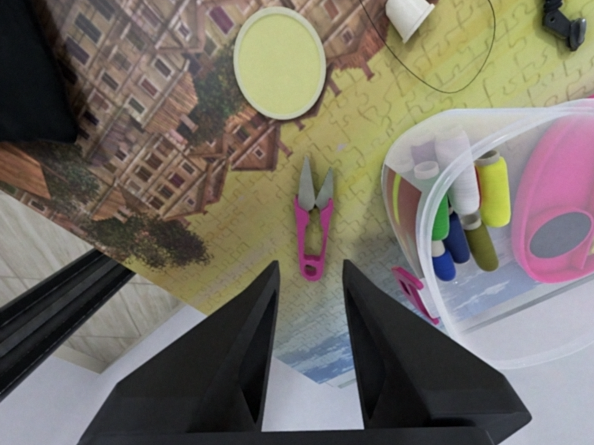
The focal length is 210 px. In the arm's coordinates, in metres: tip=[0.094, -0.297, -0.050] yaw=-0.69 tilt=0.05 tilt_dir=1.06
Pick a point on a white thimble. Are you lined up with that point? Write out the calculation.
White thimble: at (402, 7)
Spot straight below the gripper: (311, 225)
Gap right in the picture ~ 0.041 m
Gap up in the picture ~ 0.115 m
Picture right, in the arm's axes = (cos(yaw), sin(yaw)) = (cos(-0.69), sin(-0.69)) = (0.771, -0.637)
Picture up, in the arm's axes = (-sin(yaw), cos(yaw)) = (0.637, 0.771)
Move = gap right * picture right + gap up * picture up = 0.041 * (0.771, -0.637) + 0.115 * (0.637, 0.771) = (0.105, 0.063) m
New position = tip + move = (0.094, -0.297) + (0.105, 0.063) = (0.199, -0.234) m
Distance to move = sqrt(0.105**2 + 0.063**2) = 0.122 m
Lined up (within 0.02 m)? 0.122 >= 0.02, so no
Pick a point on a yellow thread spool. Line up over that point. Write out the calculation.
Yellow thread spool: at (492, 189)
Spot straight below the gripper: (311, 225)
Gap right in the picture ~ 0.108 m
Gap up in the picture ~ 0.034 m
Picture right, in the arm's axes = (cos(yaw), sin(yaw)) = (cos(-0.69), sin(-0.69)) = (0.771, -0.637)
Picture up, in the arm's axes = (-sin(yaw), cos(yaw)) = (0.637, 0.771)
Move = gap right * picture right + gap up * picture up = 0.108 * (0.771, -0.637) + 0.034 * (0.637, 0.771) = (0.105, -0.043) m
New position = tip + move = (0.094, -0.297) + (0.105, -0.043) = (0.199, -0.340) m
Distance to move = sqrt(0.105**2 + (-0.043)**2) = 0.113 m
Lined up before the move (within 0.02 m)? 0.113 >= 0.02, so no
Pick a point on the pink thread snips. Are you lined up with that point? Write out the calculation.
Pink thread snips: at (307, 192)
Spot straight below the gripper: (311, 225)
Gap right in the picture ~ -0.002 m
Gap up in the picture ~ 0.028 m
Picture right, in the arm's axes = (cos(yaw), sin(yaw)) = (cos(-0.69), sin(-0.69)) = (0.771, -0.637)
Picture up, in the arm's axes = (-sin(yaw), cos(yaw)) = (0.637, 0.771)
Move = gap right * picture right + gap up * picture up = -0.002 * (0.771, -0.637) + 0.028 * (0.637, 0.771) = (0.016, 0.023) m
New position = tip + move = (0.094, -0.297) + (0.016, 0.023) = (0.110, -0.274) m
Distance to move = sqrt(0.016**2 + 0.023**2) = 0.028 m
Lined up (within 0.02 m)? 0.028 >= 0.02, so no
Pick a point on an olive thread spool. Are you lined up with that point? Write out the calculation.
Olive thread spool: at (485, 248)
Spot straight below the gripper: (311, 225)
Gap right in the picture ~ 0.121 m
Gap up in the picture ~ -0.010 m
Picture right, in the arm's axes = (cos(yaw), sin(yaw)) = (cos(-0.69), sin(-0.69)) = (0.771, -0.637)
Picture up, in the arm's axes = (-sin(yaw), cos(yaw)) = (0.637, 0.771)
Move = gap right * picture right + gap up * picture up = 0.121 * (0.771, -0.637) + (-0.010) * (0.637, 0.771) = (0.087, -0.085) m
New position = tip + move = (0.094, -0.297) + (0.087, -0.085) = (0.181, -0.382) m
Distance to move = sqrt(0.087**2 + (-0.085)**2) = 0.122 m
Lined up (within 0.02 m)? 0.122 >= 0.02, so no
